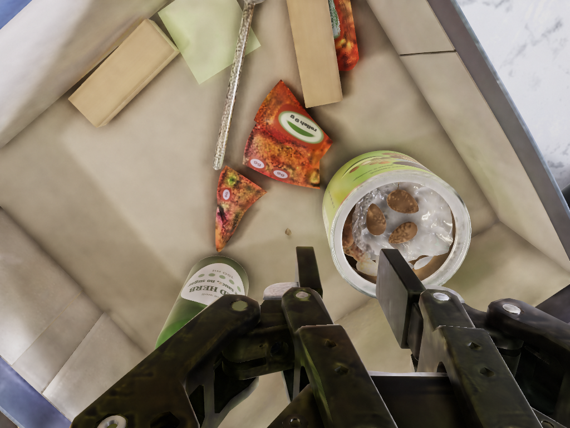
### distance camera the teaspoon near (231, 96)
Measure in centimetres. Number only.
28.4

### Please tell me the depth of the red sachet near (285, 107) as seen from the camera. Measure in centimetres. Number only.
29.1

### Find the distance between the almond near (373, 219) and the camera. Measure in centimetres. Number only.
27.6

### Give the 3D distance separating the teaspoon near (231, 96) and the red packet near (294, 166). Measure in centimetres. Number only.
6.4

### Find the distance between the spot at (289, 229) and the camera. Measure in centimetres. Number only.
32.7

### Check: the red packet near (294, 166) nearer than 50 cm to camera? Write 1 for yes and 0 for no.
1

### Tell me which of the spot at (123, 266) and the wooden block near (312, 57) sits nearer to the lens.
wooden block near (312, 57)

